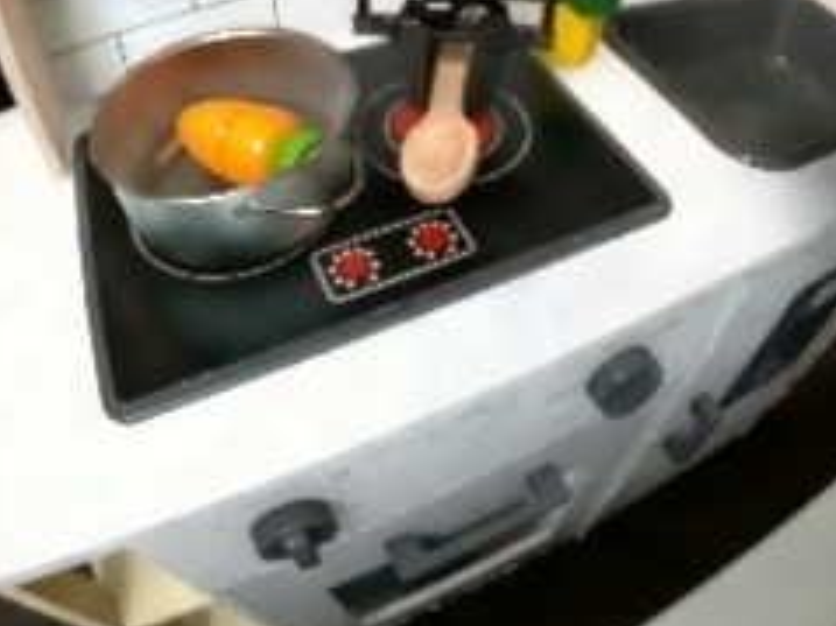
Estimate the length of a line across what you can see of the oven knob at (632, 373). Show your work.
True size ~ 3.9 cm
Opposite edges: (598, 408), (653, 353)
Apparent size = sqrt((653 - 598)**2 + (408 - 353)**2) = 78 px
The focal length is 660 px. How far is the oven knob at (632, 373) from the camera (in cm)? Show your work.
Depth = focal length * true size / apparent size = 660 * 3.9 / 78 = 33.0 cm
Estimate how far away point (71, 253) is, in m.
0.263
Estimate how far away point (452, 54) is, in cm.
34.1
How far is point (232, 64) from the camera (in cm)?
30.3
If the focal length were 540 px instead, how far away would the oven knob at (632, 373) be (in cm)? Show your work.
Depth = focal length * true size / apparent size = 540 * 3.9 / 78 = 27.0 cm
